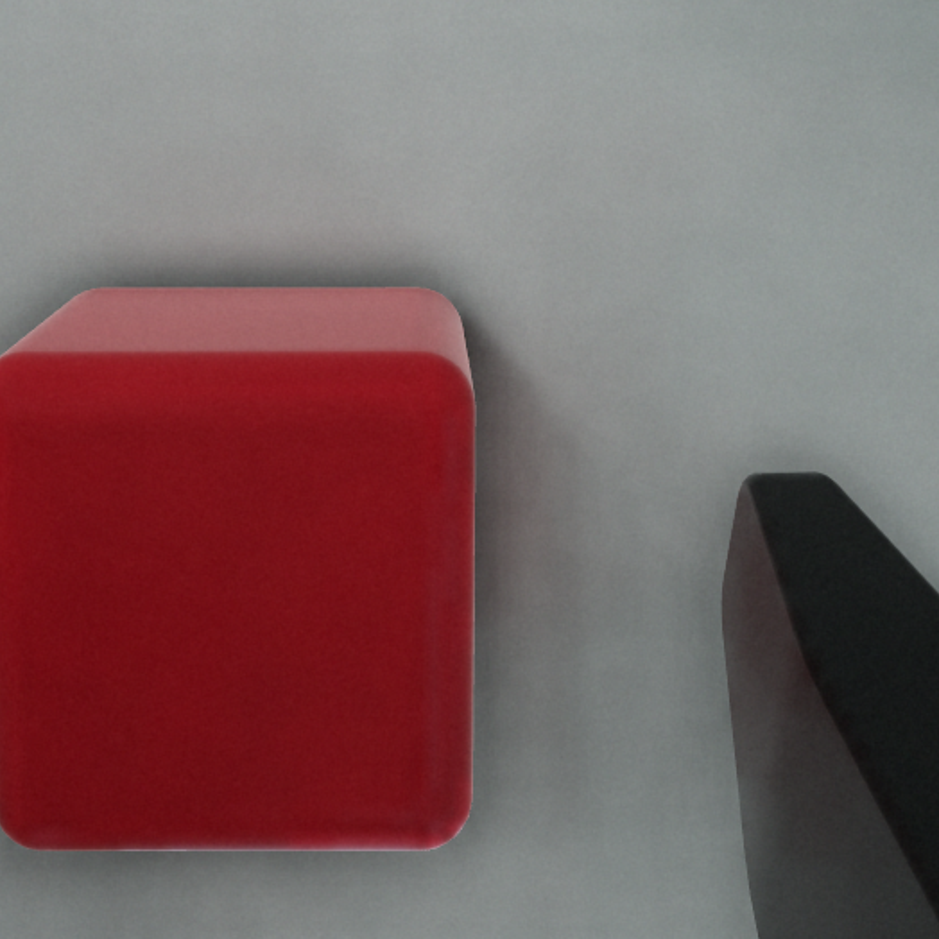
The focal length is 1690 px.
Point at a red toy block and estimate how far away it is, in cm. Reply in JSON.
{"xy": [174, 516], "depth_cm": 8.2}
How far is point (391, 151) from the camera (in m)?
0.105
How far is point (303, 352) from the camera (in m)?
0.083
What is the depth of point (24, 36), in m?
0.104
